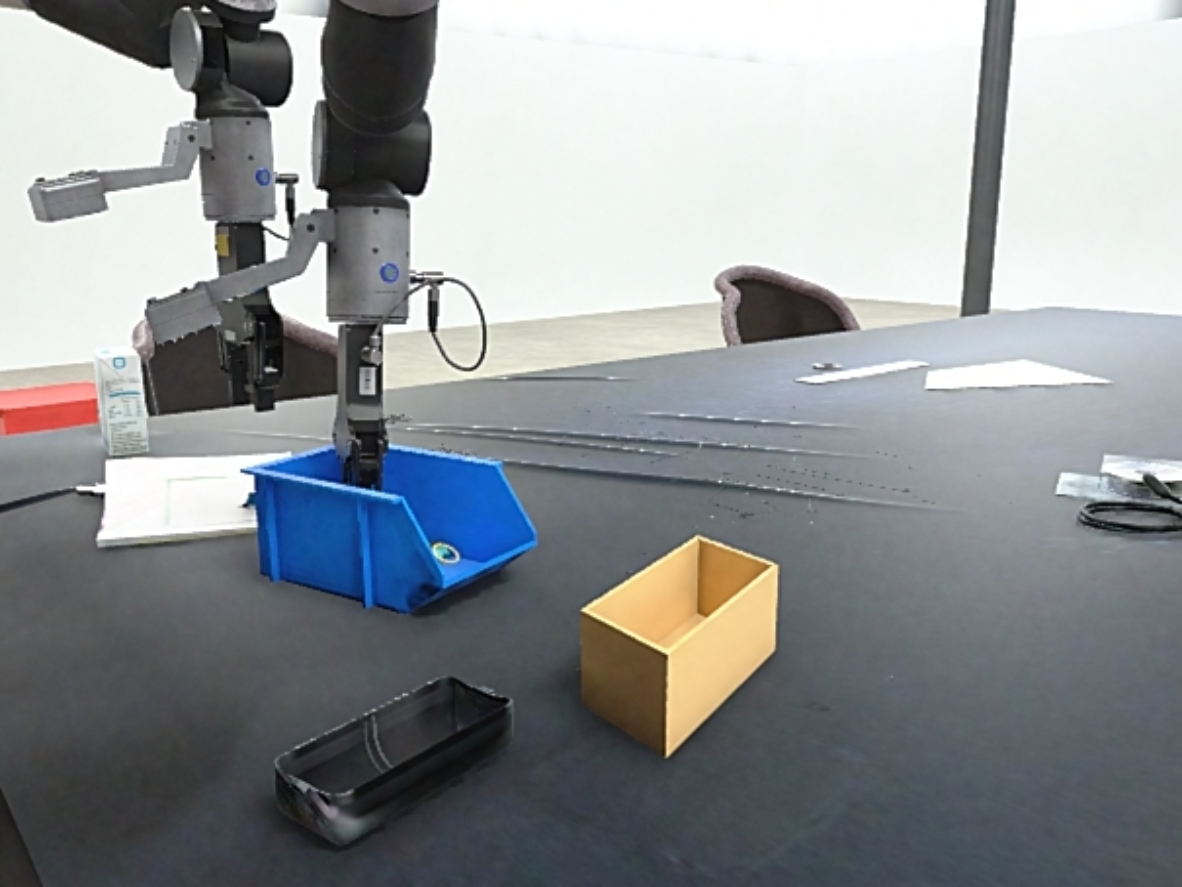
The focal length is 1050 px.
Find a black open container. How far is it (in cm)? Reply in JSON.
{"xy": [387, 762], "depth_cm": 48.0}
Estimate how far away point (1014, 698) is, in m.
0.55
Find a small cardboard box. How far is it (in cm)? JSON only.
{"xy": [671, 667], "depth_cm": 48.3}
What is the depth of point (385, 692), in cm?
56.1
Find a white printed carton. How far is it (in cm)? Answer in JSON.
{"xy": [124, 364], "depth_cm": 108.6}
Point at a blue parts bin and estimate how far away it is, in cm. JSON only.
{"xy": [309, 518], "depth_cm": 70.0}
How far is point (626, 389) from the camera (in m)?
1.46
